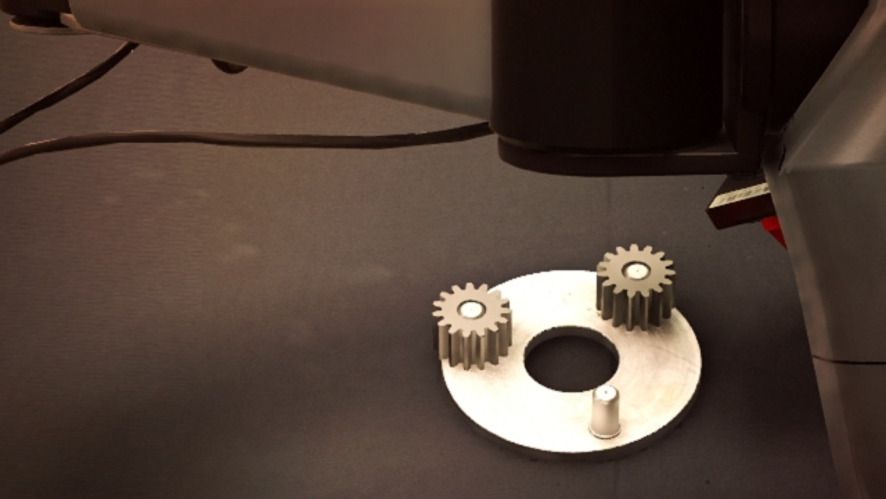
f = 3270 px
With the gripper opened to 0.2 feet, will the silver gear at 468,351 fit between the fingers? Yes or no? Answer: Yes
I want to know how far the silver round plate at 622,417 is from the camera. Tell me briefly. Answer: From the lens, the silver round plate at 622,417 is about 5.6 feet away.
